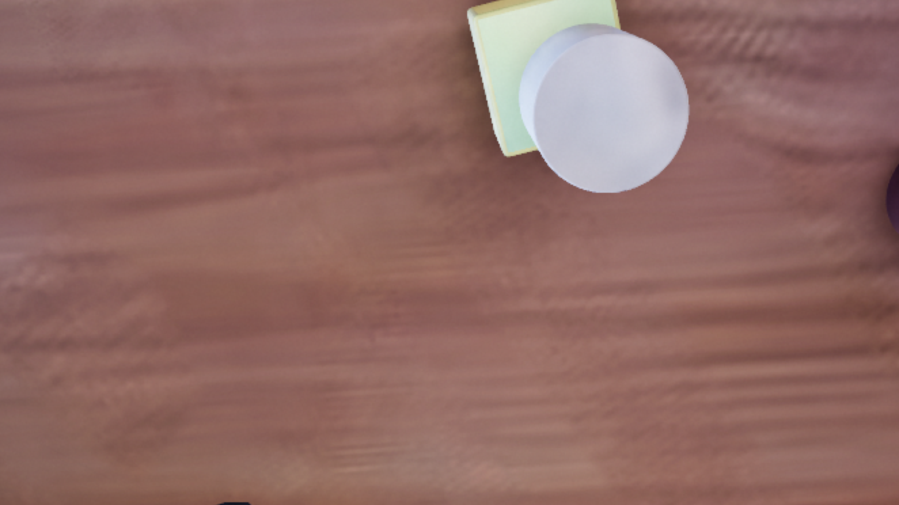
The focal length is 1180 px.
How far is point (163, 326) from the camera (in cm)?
29.0
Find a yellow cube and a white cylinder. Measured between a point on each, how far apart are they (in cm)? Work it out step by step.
Yellow cube: at (514, 23), depth ≈ 23.9 cm
White cylinder: at (618, 140), depth ≈ 21.8 cm
Difference across the image ≈ 3.3 cm
Depth difference = 23.9 − 21.8 = 2.1 cm
Straight-line distance = √(difference across the image² + depth difference²) = √(3.3² + 2.1²) = 3.9 cm
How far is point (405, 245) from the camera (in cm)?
28.5
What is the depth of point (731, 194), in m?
0.284
